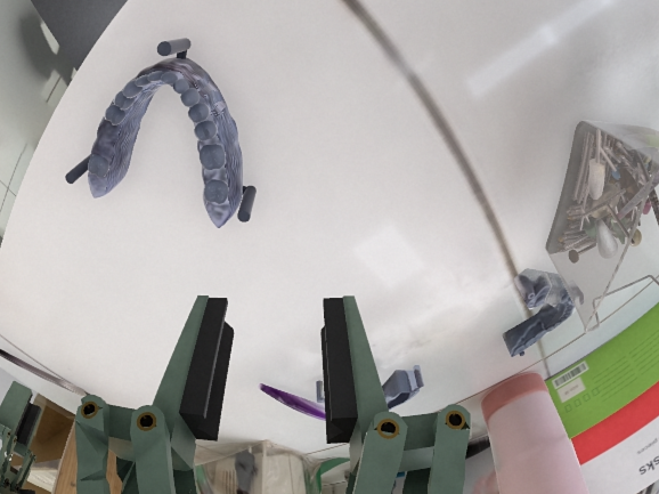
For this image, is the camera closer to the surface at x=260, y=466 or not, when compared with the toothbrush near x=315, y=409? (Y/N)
N
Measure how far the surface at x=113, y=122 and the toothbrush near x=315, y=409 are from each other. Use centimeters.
25.6 centimeters
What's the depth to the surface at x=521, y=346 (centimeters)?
22.1 centimeters
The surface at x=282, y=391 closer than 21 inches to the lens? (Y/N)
Y
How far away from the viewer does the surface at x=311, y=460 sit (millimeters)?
381 millimeters
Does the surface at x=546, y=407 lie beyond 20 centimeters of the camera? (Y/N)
Y
